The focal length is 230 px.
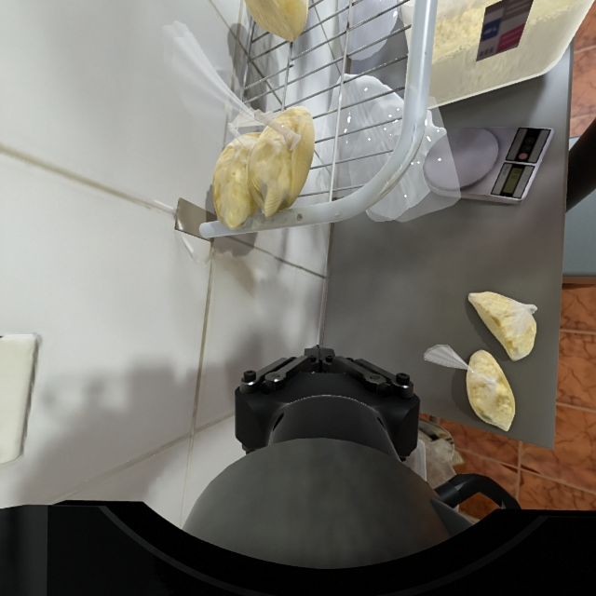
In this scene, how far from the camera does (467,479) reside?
74 millimetres

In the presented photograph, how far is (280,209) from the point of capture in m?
0.282

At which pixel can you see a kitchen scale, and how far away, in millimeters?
(491, 174), 535 millimeters

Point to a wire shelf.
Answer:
[360,200]

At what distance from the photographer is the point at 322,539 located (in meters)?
0.029

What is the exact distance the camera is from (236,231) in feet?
1.062

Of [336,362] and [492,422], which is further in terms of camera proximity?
[492,422]

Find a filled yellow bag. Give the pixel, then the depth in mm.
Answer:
[285,155], 249 mm

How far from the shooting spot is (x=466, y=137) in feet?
1.834

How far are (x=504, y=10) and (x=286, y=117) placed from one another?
1.613 feet

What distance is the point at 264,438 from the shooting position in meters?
0.103

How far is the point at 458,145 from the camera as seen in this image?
565 mm

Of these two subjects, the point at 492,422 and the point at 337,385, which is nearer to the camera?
the point at 337,385

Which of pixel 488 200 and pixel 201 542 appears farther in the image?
pixel 488 200

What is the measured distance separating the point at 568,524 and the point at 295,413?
0.084 m

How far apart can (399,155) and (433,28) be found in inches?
5.03

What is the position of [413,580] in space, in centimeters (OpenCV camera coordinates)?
(0.6, 1.4, 1.2)

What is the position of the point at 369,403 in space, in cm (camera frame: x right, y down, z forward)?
(3.3, 4.9, 11.0)

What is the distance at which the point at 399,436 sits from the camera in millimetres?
103

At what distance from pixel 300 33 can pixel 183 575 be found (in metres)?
0.481
